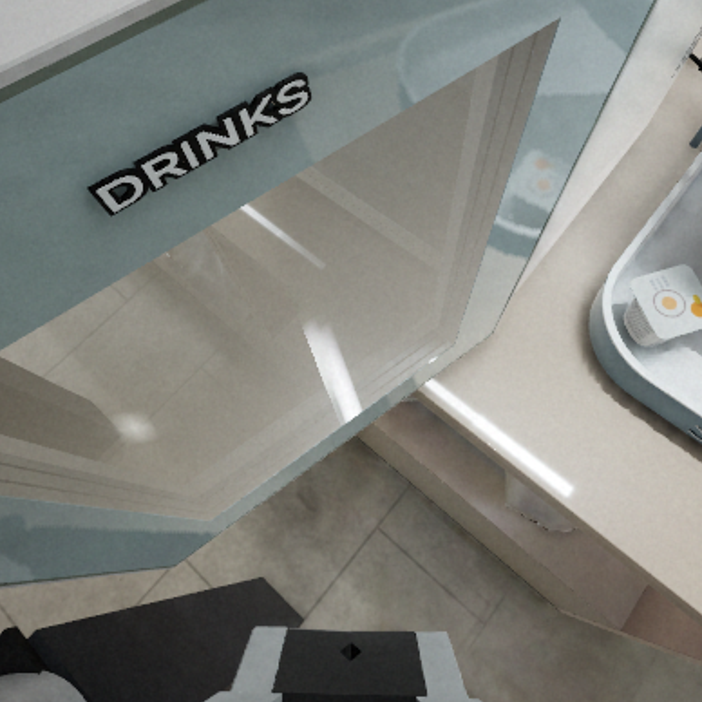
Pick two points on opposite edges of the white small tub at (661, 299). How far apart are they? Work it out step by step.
True size ≈ 6.5 cm
Edges: (655, 271), (677, 336)
Size in the image = √((677 − 655)² + (336 − 271)²) = 69 px
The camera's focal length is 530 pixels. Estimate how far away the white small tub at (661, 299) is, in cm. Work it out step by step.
Distance from the camera = focal length × true size ÷ size in the image = 530 × 6.5 ÷ 69 = 49.9 cm
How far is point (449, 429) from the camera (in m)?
1.017
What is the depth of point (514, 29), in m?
0.166
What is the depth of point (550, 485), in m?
0.495
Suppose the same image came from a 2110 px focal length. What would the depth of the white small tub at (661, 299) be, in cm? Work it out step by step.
Distance from the camera = focal length × true size ÷ size in the image = 2110 × 6.5 ÷ 69 = 198.8 cm
